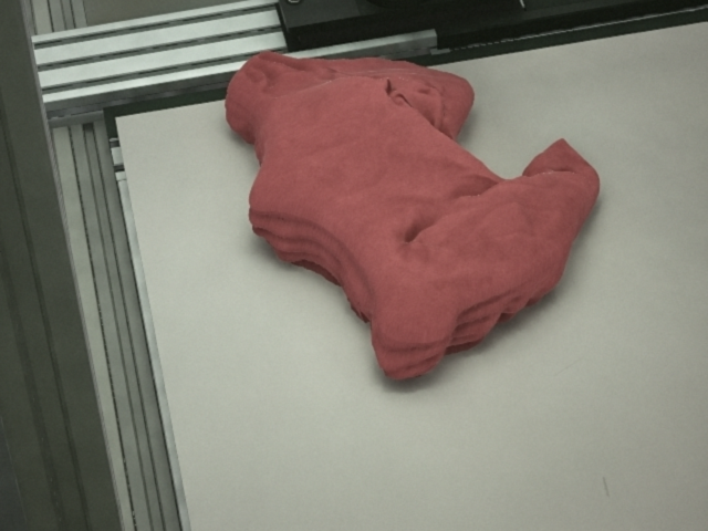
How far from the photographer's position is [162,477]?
1502 millimetres

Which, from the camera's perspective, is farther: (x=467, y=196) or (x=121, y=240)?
(x=121, y=240)

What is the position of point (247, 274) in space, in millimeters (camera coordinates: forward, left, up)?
(1592, 79, -7)

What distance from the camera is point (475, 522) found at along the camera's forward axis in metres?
1.419

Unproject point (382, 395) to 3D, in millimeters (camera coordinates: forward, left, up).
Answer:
(1502, -20, -91)

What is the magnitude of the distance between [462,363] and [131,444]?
24.2 centimetres

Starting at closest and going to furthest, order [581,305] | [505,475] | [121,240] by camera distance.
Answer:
[505,475] < [581,305] < [121,240]

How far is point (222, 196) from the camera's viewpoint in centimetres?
165.4

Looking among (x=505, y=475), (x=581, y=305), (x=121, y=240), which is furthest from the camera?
(x=121, y=240)

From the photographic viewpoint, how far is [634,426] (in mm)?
1472

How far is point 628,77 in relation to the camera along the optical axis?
5.683 feet

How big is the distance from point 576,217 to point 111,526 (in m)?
0.707

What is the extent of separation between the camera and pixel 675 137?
5.508 ft

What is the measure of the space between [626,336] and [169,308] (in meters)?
0.331

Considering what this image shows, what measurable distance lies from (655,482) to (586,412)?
0.249 ft

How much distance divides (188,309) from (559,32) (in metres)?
0.439

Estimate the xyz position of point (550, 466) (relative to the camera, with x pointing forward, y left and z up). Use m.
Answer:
(1.450, -0.132, -0.135)

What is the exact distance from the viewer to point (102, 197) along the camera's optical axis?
67.80 inches

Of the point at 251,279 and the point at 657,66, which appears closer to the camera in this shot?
the point at 251,279

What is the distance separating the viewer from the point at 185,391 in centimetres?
151.3

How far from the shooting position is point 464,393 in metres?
1.500

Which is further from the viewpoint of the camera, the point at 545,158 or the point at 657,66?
the point at 657,66

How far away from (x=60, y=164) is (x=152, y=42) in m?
0.137
